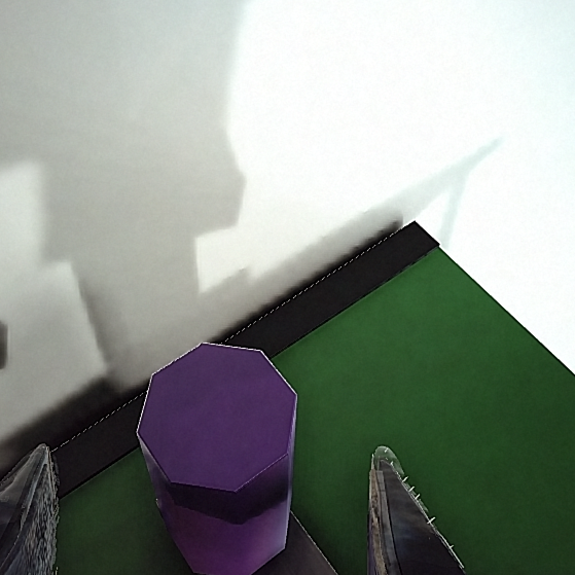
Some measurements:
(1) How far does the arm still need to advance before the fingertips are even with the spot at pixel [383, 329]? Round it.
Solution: around 5 cm
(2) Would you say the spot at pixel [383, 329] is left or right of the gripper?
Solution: right
